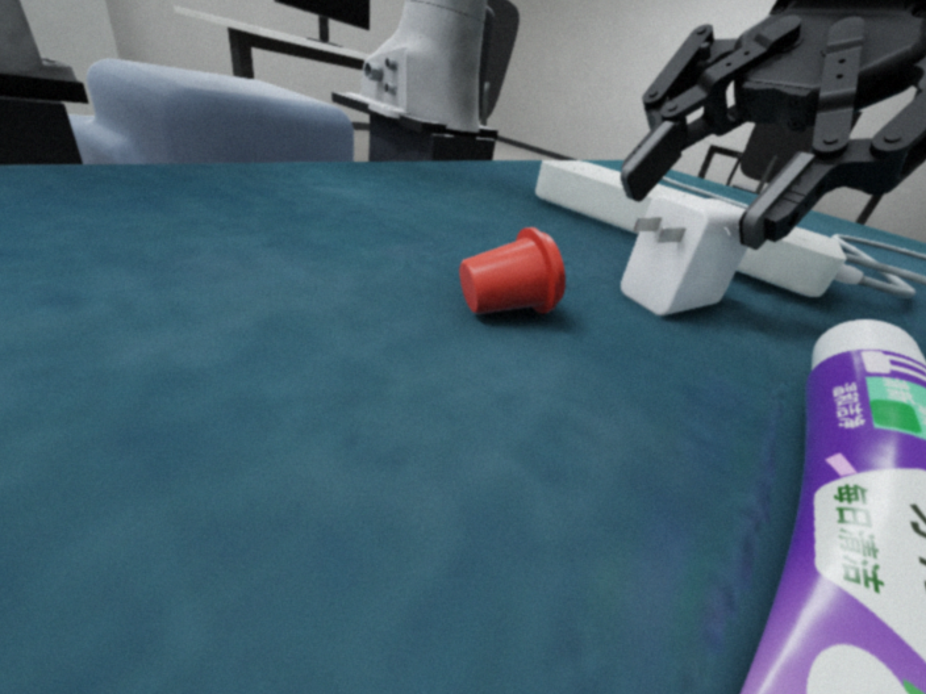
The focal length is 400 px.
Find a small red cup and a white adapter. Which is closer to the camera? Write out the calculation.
Small red cup: at (492, 279), depth: about 13.9 cm
White adapter: at (696, 247), depth: about 16.8 cm
Compare the depths: 13.9 < 16.8
Answer: small red cup
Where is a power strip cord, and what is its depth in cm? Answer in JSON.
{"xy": [874, 243], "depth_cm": 53.3}
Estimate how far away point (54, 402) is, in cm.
8.3
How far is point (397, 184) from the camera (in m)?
0.287
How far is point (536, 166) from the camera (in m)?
0.506
